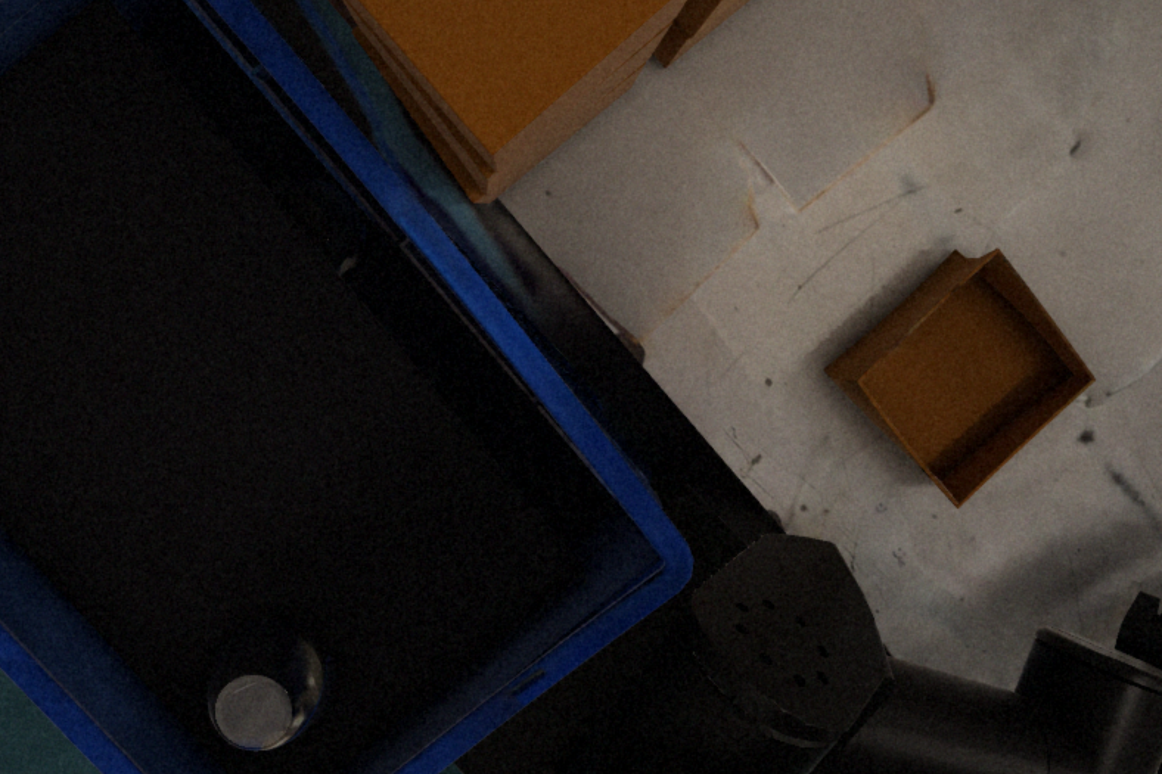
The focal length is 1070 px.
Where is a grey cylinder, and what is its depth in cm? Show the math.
Pixel: (264, 701)
Edge pixels: (207, 684), (336, 684)
Apparent size = 336 - 207 = 129 px
Real size ≈ 8.6 cm
Depth = focal length × real size / apparent size = 1070 × 8.6 / 129 = 71.3 cm
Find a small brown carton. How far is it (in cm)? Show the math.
Pixel: (1003, 358)
Edge pixels: (890, 439), (1039, 301)
Apparent size = √((1039 - 890)² + (439 - 301)²) = 203 px
Real size ≈ 14.3 cm
Depth = focal length × real size / apparent size = 1070 × 14.3 / 203 = 75.4 cm
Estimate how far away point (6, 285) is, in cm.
70.2
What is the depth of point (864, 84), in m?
0.784
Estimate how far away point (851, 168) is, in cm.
78.9
